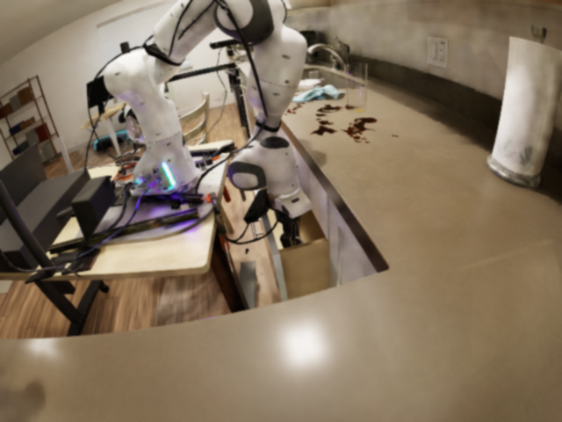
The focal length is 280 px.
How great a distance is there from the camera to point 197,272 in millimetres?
547

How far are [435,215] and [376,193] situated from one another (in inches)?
4.52

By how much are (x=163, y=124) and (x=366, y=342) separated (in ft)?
2.153

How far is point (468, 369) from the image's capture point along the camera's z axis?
0.696 ft

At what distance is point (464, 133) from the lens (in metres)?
0.662

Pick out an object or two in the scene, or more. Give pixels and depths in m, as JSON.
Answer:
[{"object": "clear glass", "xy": [352, 90], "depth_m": 0.787}, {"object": "paper towel holder", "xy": [514, 179], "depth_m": 0.441}, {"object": "seat", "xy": [193, 134], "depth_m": 1.247}, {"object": "white paper towel roll", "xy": [537, 86], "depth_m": 0.317}]

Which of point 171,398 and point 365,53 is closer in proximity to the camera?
point 171,398

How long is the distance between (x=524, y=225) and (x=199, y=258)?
2.097 feet

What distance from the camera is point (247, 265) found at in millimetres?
1488

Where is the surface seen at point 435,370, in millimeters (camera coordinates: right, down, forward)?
(161, 166, 223)

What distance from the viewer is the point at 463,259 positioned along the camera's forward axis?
0.330m

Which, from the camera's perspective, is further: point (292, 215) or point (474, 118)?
point (474, 118)

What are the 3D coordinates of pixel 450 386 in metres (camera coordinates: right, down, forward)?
(0.173, 0.179, 0.204)

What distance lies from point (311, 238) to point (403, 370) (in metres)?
0.851

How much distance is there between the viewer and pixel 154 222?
628 mm

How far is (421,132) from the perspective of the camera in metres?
0.680

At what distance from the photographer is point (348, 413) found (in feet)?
0.683

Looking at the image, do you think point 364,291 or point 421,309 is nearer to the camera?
point 421,309
